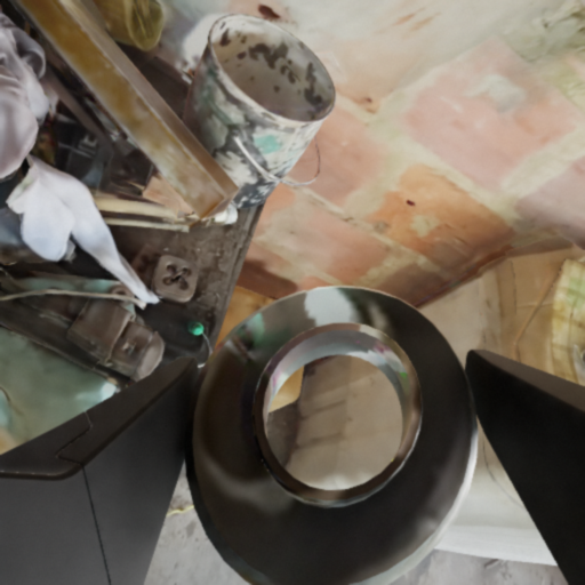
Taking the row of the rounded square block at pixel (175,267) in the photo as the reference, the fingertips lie below it.
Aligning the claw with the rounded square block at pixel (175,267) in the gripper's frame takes 13.7 cm left and 7.6 cm down.
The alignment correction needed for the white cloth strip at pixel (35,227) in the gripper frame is 24.5 cm left and 1.7 cm down.
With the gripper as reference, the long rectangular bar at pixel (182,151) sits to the left.
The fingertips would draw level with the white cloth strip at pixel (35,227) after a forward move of 29.8 cm.
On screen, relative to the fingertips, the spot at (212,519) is lower.
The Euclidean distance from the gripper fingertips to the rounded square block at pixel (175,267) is 39.8 cm.
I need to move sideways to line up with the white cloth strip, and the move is 24.5 cm left.
